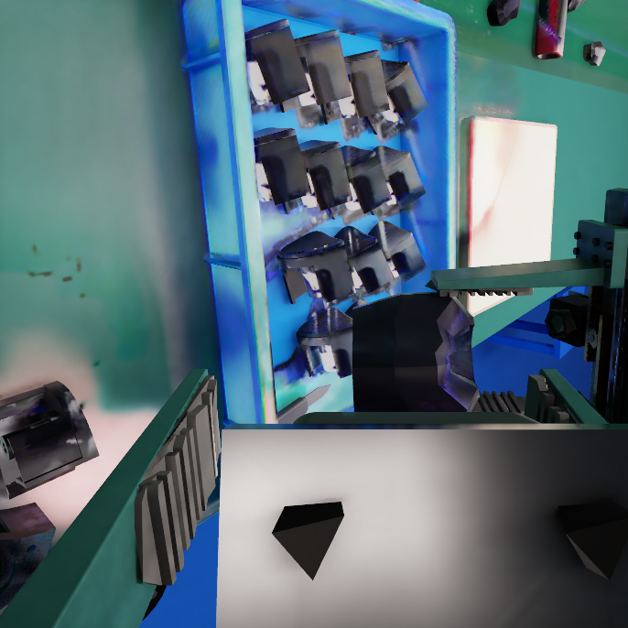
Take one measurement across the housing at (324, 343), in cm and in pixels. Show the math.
Physical size ≈ 6.0 cm
Endpoints: (324, 310), (324, 368)
Size in pixels = 368 - 310 = 58 px
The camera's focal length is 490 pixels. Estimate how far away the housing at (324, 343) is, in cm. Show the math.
Depth = focal length × physical size / size in pixels = 490 × 6.0 / 58 = 50.7 cm
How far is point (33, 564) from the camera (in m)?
0.306
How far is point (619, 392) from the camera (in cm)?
23.7
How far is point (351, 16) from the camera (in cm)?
45.9
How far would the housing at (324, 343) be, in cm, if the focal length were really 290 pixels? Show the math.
Depth = focal length × physical size / size in pixels = 290 × 6.0 / 58 = 30.0 cm
